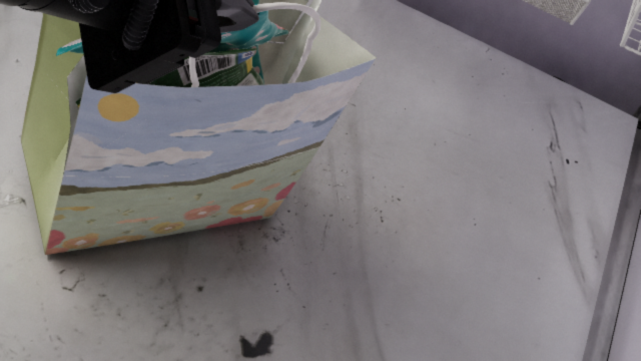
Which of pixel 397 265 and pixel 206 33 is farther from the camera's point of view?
pixel 397 265

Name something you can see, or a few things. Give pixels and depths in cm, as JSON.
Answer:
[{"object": "white wire basket", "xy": [634, 18], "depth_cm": 64.4}]

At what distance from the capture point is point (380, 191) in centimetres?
93.8

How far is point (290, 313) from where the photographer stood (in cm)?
82.1

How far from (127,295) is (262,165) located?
16.6 cm

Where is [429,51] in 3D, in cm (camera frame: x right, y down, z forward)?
(12.7, -15.1, 109.5)

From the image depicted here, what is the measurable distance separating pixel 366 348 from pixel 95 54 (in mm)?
441

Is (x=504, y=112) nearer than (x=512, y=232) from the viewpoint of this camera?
No

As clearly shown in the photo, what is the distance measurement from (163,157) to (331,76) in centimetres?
13.6

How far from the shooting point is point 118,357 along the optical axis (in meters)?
0.754

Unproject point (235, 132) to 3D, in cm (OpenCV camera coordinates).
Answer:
(-6.0, -3.4, 66.3)

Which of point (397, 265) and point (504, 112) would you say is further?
point (504, 112)

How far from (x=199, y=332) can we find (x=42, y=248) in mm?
154

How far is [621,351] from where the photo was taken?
0.858m

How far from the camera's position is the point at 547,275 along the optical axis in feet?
3.035

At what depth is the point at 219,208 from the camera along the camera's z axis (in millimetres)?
807

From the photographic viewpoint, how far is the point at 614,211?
3.302 ft

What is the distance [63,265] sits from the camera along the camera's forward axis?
0.793 m
